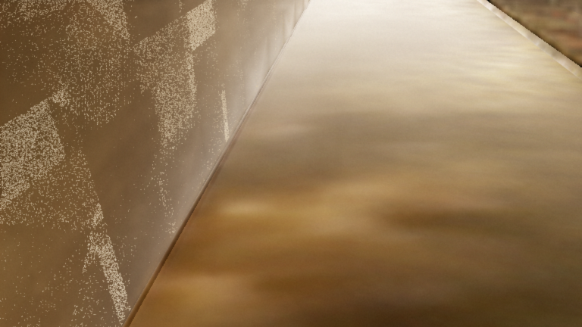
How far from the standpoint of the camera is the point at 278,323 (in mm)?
86

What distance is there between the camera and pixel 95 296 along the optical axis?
73mm

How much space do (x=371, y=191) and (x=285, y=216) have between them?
0.095 ft

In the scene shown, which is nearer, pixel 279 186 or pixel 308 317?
pixel 308 317

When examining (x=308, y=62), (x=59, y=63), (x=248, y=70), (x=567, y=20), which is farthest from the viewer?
(x=567, y=20)

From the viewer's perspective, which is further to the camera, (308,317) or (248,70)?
(248,70)

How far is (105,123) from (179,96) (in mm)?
33

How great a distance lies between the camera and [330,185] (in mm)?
130

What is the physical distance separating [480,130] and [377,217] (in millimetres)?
73

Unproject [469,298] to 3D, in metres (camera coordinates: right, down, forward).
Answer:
(0.039, 0.030, 0.092)

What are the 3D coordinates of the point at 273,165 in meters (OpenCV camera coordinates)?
(-0.006, 0.001, 0.140)

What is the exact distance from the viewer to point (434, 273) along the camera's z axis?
0.322 ft

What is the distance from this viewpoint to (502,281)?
96 mm

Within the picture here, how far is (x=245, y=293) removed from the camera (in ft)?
0.306

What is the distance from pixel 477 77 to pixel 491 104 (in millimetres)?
36

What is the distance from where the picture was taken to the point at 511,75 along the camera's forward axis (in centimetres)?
21.7

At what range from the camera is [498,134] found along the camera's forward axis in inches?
6.27

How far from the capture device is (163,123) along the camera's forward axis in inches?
3.76

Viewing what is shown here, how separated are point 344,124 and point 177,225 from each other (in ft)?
0.275

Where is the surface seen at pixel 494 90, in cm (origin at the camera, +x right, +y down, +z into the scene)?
(9.7, -3.5, 19.8)

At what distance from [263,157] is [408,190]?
5.0 cm

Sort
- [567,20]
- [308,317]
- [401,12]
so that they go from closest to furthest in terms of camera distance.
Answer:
[308,317]
[567,20]
[401,12]

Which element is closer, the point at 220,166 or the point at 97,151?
the point at 97,151
